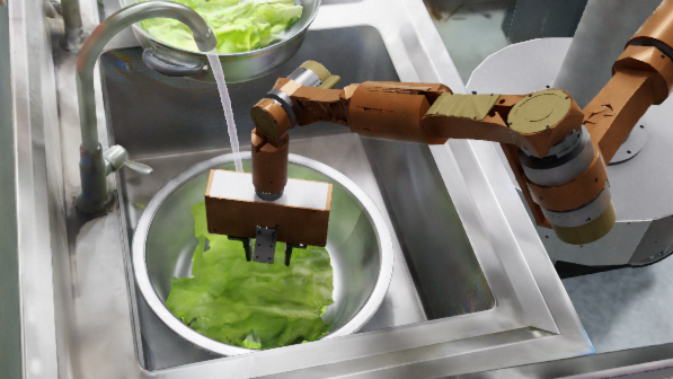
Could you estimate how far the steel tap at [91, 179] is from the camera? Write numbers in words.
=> ninety-eight centimetres
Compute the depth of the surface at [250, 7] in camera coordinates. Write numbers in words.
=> one hundred twenty-five centimetres
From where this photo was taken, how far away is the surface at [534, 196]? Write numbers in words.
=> seventy-eight centimetres
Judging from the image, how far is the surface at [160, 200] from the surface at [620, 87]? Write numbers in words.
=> sixty-six centimetres
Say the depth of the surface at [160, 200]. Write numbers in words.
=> one hundred twenty-one centimetres
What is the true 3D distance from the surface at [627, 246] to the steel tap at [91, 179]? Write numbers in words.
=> one hundred twelve centimetres
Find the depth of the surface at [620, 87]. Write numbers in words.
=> eighty-one centimetres
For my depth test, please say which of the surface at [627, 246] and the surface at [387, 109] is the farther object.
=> the surface at [627, 246]
